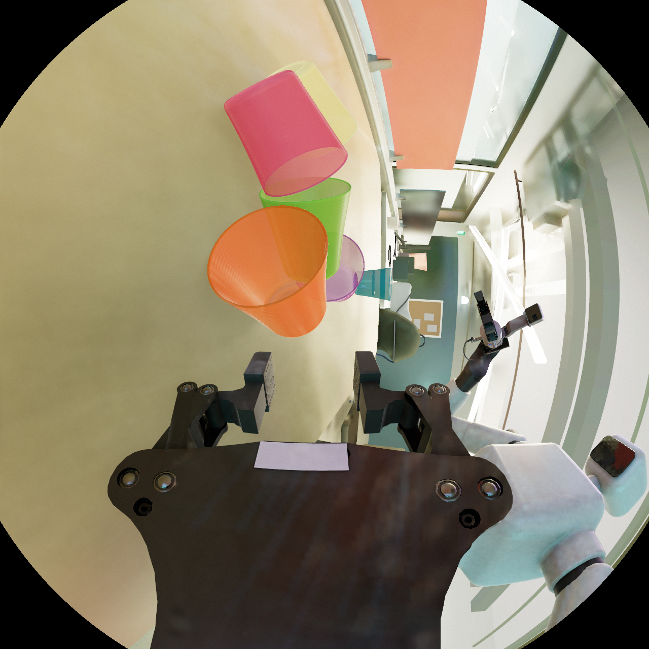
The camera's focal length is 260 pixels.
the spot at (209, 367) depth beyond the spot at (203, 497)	116 mm
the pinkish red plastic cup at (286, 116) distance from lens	125 mm
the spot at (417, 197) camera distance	1539 mm
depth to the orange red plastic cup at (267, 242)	183 mm
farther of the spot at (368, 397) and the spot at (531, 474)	the spot at (531, 474)
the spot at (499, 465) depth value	335 mm
